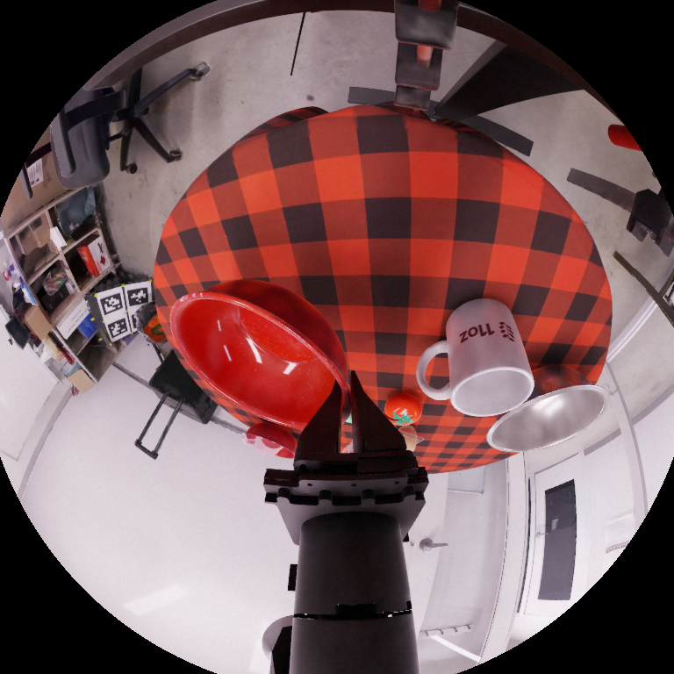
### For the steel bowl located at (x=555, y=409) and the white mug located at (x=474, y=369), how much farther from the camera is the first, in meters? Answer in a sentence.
The difference in camera distance, the steel bowl located at (x=555, y=409) minus the white mug located at (x=474, y=369), is 0.111 meters.

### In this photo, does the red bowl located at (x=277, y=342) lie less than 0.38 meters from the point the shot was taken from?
Yes.

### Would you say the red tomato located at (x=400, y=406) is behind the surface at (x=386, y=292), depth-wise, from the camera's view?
Yes.

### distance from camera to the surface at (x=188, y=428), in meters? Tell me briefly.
The surface at (x=188, y=428) is at a depth of 1.387 meters.

